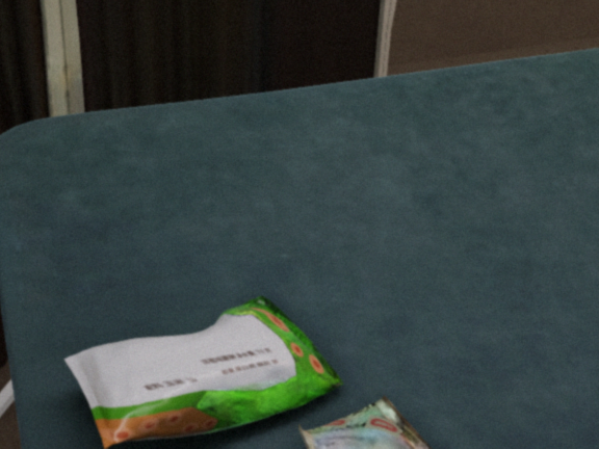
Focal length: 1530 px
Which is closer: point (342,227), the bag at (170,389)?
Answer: The bag at (170,389) is closer.
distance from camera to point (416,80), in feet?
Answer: It's 4.4 ft away.
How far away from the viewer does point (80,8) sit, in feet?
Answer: Point (80,8) sits about 5.1 ft away.
